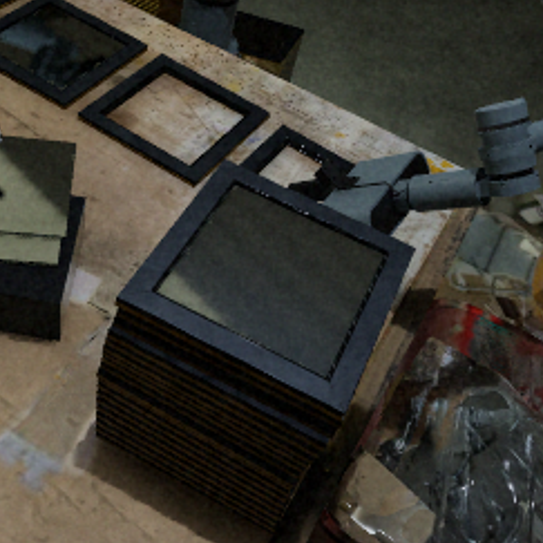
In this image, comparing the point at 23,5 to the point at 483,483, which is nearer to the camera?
the point at 483,483

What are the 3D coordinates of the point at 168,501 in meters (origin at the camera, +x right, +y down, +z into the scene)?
(-0.105, 0.233, 0.786)

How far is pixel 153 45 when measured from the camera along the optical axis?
126.7 centimetres

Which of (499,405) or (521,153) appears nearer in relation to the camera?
(521,153)

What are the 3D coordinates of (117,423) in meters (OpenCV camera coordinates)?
(-0.156, 0.153, 0.775)

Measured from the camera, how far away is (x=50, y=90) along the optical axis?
112.2 cm

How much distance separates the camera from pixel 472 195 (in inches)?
32.73

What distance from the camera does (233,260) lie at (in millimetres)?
697

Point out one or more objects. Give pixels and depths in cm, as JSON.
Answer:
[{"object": "square mirror", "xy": [27, 175], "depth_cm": 91.2}]

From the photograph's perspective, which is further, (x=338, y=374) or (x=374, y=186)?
(x=374, y=186)

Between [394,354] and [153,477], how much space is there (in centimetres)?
35.5

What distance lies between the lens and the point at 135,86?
3.842ft

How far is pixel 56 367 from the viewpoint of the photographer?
0.853m

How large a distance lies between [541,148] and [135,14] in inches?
30.58

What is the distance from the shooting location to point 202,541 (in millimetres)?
768

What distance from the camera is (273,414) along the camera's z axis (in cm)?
64.6

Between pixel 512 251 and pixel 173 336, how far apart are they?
6.752 feet

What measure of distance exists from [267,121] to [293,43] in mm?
1185
